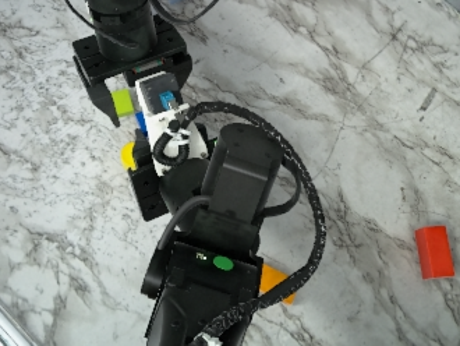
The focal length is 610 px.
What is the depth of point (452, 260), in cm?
77.0
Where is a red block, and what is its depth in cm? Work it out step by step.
Location: (439, 257)
Edges: (429, 226), (439, 278)
Size in the image = sqrt((439 - 429)**2 + (278 - 226)**2) = 53 px
True size ~ 6.2 cm
Distance from the camera = focal length * true size / size in the image = 610 * 6.2 / 53 = 71.4 cm
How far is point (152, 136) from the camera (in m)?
0.57
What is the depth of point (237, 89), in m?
0.80
